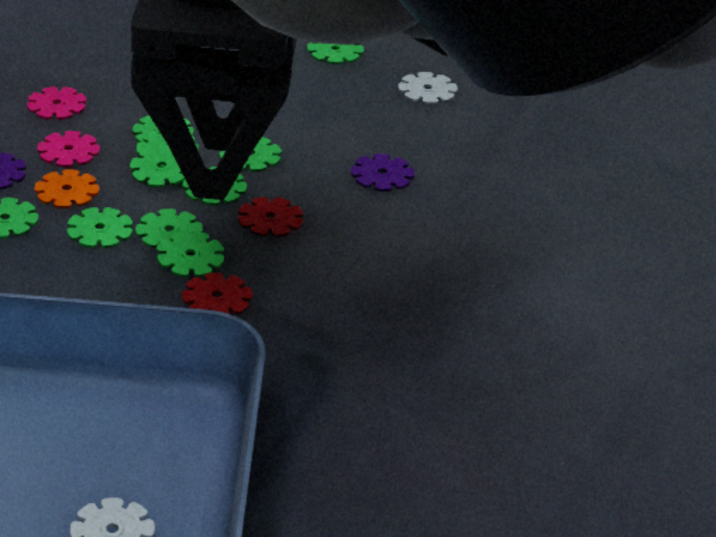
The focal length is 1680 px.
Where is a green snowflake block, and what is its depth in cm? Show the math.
Pixel: (181, 260)
Edges: (159, 254), (220, 254)
Size in pixels = 220 - 159 = 61 px
True size ~ 2.9 cm
Depth = focal length * true size / size in pixels = 1680 * 2.9 / 61 = 79.9 cm
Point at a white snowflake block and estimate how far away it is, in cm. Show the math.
Pixel: (410, 85)
Edges: (398, 88), (457, 88)
Size in pixels = 457 - 398 = 59 px
True size ~ 3.3 cm
Depth = focal length * true size / size in pixels = 1680 * 3.3 / 59 = 94.0 cm
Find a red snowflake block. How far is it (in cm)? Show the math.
Pixel: (214, 282)
Edges: (186, 287), (251, 297)
Size in pixels = sqrt((251 - 186)**2 + (297 - 287)**2) = 66 px
True size ~ 3.1 cm
Depth = focal length * true size / size in pixels = 1680 * 3.1 / 66 = 78.9 cm
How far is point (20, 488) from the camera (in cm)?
66.6
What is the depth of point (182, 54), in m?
0.720
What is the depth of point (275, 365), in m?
0.734
